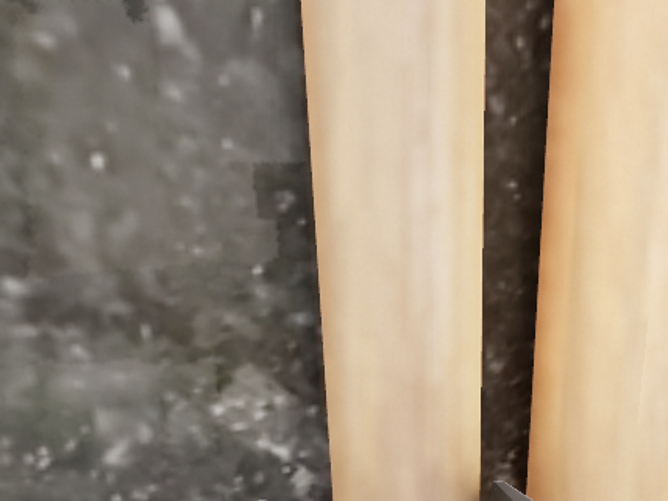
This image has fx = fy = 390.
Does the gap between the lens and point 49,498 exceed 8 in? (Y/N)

N

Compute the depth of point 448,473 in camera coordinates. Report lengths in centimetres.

The camera is 7.6 cm from point 448,473.

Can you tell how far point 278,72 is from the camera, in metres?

0.104 m, roughly.

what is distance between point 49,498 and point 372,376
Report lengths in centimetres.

10.2 cm or so.

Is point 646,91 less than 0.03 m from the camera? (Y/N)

N

